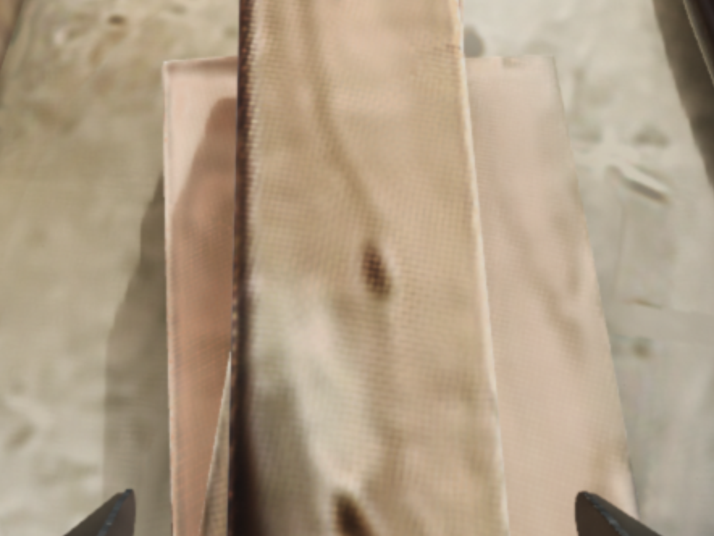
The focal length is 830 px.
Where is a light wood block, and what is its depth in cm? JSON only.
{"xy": [319, 63], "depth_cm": 16.7}
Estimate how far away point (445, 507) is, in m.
0.135
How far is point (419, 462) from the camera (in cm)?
13.7
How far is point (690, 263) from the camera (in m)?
0.247
